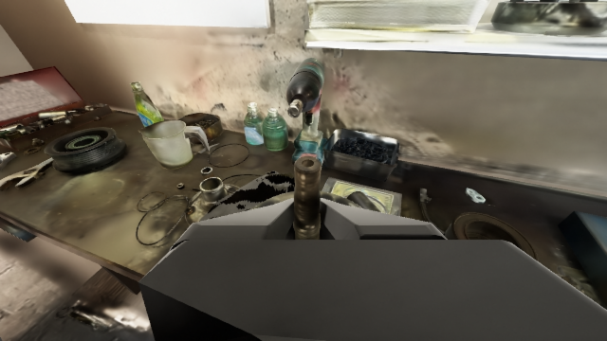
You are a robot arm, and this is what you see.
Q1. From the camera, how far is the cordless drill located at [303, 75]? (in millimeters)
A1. 356 millimeters

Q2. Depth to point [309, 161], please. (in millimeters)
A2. 87 millimeters

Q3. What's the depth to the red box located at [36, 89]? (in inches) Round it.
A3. 27 inches

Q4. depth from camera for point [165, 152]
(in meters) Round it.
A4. 0.48 meters

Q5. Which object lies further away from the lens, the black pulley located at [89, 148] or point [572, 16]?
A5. The black pulley located at [89, 148]

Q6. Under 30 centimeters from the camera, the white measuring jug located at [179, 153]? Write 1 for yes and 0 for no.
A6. 0

